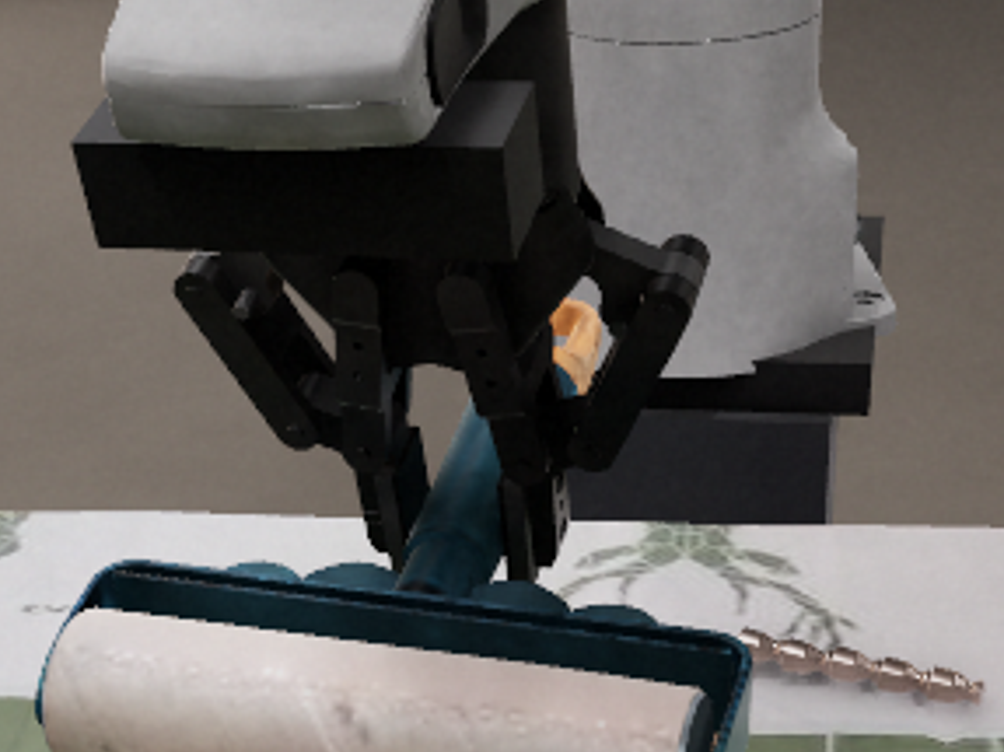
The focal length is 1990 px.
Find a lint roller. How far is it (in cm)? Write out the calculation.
Pixel: (257, 655)
Edges: (131, 559), (751, 667)
Size in the image = sqrt((751 - 131)^2 + (667 - 559)^2) = 629 px
Real size ≈ 16.4 cm
Depth = focal length * real size / size in the image = 1990 * 16.4 / 629 = 51.9 cm
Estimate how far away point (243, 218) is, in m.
0.402
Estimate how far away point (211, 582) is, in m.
0.527
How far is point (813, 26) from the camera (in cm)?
82.8
